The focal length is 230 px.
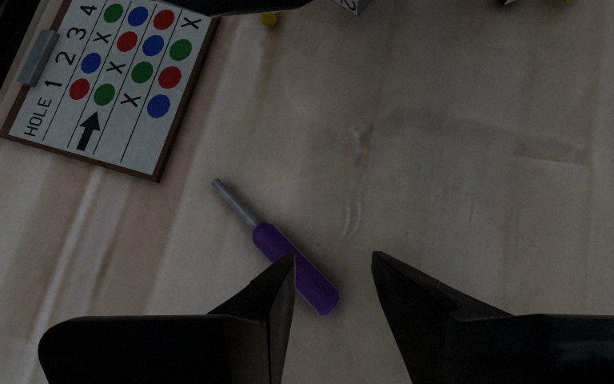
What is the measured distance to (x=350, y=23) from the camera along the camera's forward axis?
19.5 cm

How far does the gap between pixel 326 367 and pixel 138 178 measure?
207 mm

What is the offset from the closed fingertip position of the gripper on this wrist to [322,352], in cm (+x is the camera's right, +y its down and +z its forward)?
(-0.2, 7.2, 4.6)

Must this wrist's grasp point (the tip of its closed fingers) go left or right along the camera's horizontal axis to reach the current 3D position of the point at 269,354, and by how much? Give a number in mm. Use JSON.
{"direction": "left", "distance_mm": 22}

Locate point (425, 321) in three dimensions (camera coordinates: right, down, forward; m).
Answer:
(0.033, 0.036, 0.065)

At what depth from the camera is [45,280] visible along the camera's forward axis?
195mm

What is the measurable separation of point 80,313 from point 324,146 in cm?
23.4

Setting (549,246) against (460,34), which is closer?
(549,246)

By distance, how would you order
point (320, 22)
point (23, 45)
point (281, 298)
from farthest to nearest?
point (23, 45), point (320, 22), point (281, 298)

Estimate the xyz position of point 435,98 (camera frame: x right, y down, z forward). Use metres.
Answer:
(0.096, -0.069, 0.173)

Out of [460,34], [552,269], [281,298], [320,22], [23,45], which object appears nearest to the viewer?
[281,298]

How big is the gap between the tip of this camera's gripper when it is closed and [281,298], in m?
0.041

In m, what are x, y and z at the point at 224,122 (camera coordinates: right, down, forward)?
(-0.070, -0.058, 0.196)

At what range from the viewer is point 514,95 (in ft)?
0.542

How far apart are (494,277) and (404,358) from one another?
0.362 ft

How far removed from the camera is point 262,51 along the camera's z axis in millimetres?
203

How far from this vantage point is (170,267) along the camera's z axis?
0.592 ft

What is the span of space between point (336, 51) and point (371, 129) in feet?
0.244

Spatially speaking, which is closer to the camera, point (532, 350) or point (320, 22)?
point (532, 350)

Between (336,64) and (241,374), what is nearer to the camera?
(241,374)

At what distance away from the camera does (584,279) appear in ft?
0.460

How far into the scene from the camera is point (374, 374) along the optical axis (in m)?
0.148

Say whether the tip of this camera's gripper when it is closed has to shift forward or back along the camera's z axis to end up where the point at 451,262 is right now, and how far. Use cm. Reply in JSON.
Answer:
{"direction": "forward", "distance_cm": 4.4}

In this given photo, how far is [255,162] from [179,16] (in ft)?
0.537

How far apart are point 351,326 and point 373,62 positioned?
19.7cm

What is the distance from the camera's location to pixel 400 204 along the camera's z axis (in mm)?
163

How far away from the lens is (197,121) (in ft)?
0.657
